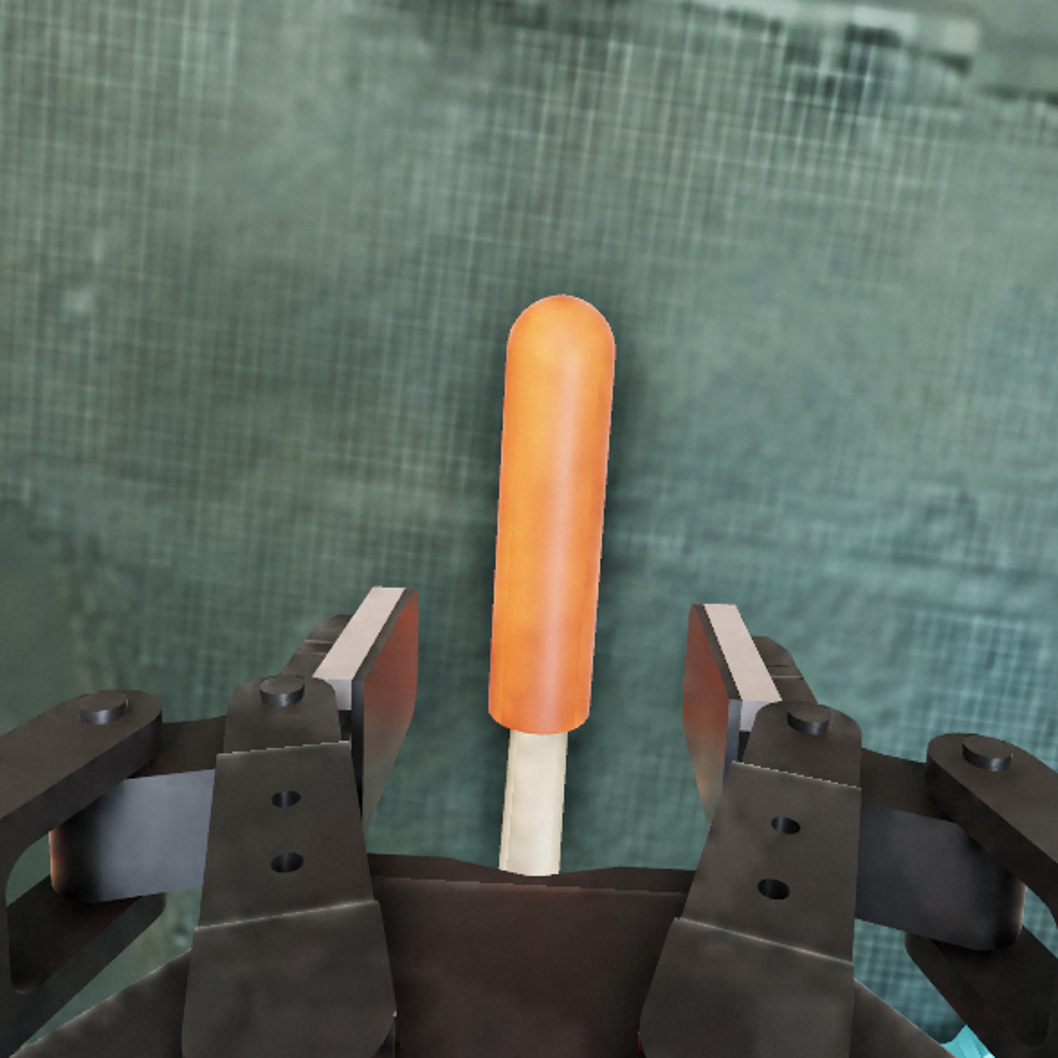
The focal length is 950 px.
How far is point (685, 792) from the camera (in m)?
0.191
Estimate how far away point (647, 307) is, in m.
0.174
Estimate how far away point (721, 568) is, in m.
0.183
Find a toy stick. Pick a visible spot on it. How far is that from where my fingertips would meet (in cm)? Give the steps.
Where the fingertips would meet: pixel (550, 665), depth ~ 15.2 cm
Toy stick: pixel (559, 422), depth ~ 15.8 cm
Forward = object depth - fingertip depth = 15.8 - 15.2 = 0.6 cm
Right of the fingertips ~ 0.1 cm
Down from the fingertips ~ -3.9 cm
Distance = sqrt(forward**2 + right**2 + down**2) = sqrt(0.6**2 + 0.1**2 + (-3.9)**2) = 3.9 cm
